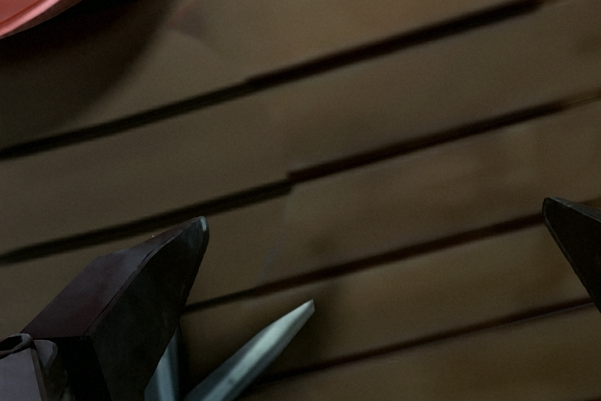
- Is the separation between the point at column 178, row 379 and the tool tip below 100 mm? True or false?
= false
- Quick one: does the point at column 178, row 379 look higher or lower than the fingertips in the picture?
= lower
